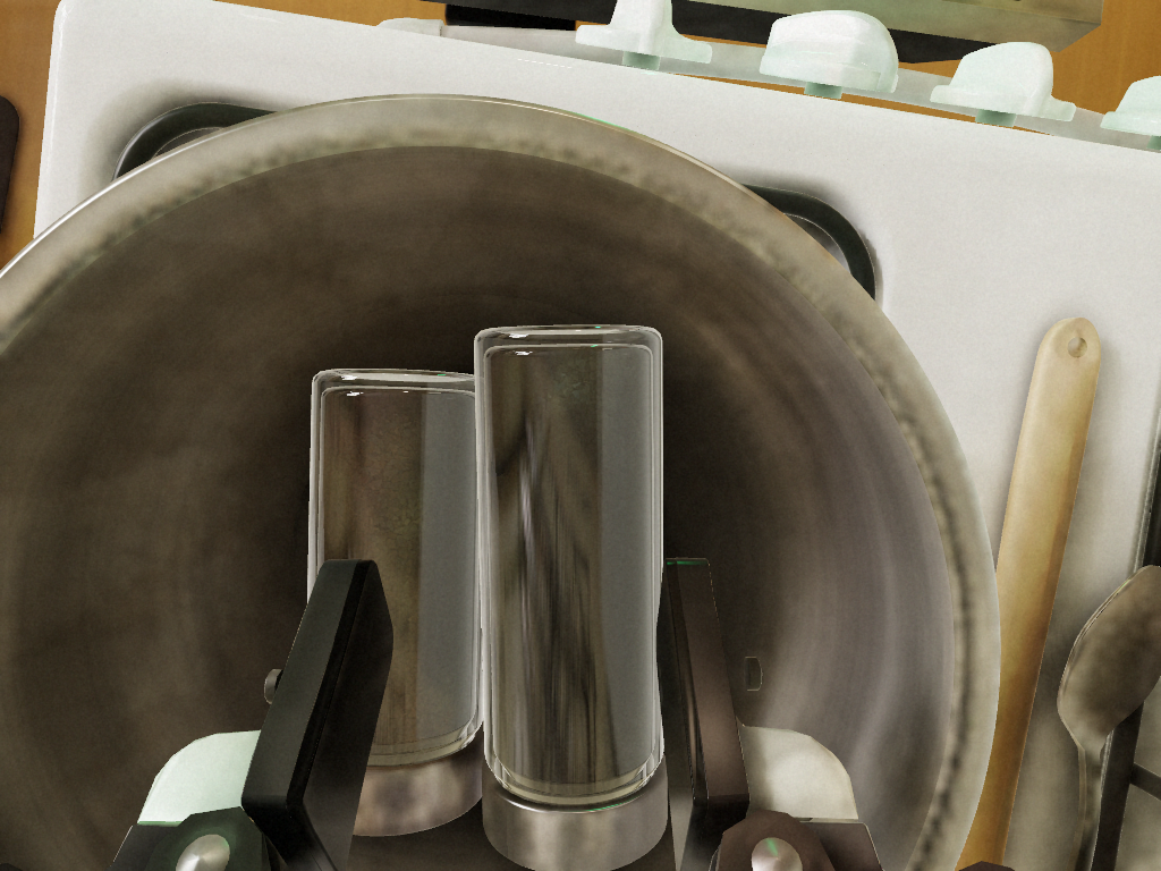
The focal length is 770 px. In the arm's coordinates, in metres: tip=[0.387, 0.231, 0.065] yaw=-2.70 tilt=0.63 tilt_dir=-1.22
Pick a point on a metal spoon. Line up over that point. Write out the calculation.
Metal spoon: pixel (1111, 643)
Where the gripper would land: (523, 546)
Offset right in the picture ≈ 0.187 m
Offset up in the picture ≈ -0.050 m
Picture right, in the arm's axes = (cos(yaw), sin(yaw)) = (cos(-2.70), sin(-2.70)) = (-0.904, -0.427)
Picture up, in the arm's axes = (-sin(yaw), cos(yaw)) = (0.427, -0.904)
Move = offset right * picture right + offset up * picture up = 0.187 * (-0.904, -0.427) + (-0.050) * (0.427, -0.904) = (-0.190, -0.035) m
New position = tip + move = (0.387, 0.231) + (-0.190, -0.035) = (0.197, 0.196) m
Distance to move = sqrt((-0.190)^2 + (-0.035)^2) = 0.193 m
Lined up before moving (within 0.02 m)? 0.193 >= 0.02, so no
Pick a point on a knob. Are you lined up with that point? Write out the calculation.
Knob: pixel (1013, 91)
Where the gripper would land: (523, 546)
Offset right in the picture ≈ 0.175 m
Offset up in the picture ≈ 0.139 m
Picture right, in the arm's axes = (cos(yaw), sin(yaw)) = (cos(-2.70), sin(-2.70)) = (-0.904, -0.427)
Picture up, in the arm's axes = (-sin(yaw), cos(yaw)) = (0.427, -0.904)
Move = offset right * picture right + offset up * picture up = 0.175 * (-0.904, -0.427) + 0.139 * (0.427, -0.904) = (-0.099, -0.200) m
New position = tip + move = (0.387, 0.231) + (-0.099, -0.200) = (0.288, 0.031) m
Distance to move = sqrt((-0.099)^2 + (-0.200)^2) = 0.223 m
Lined up (within 0.02 m)? 0.223 >= 0.02, so no
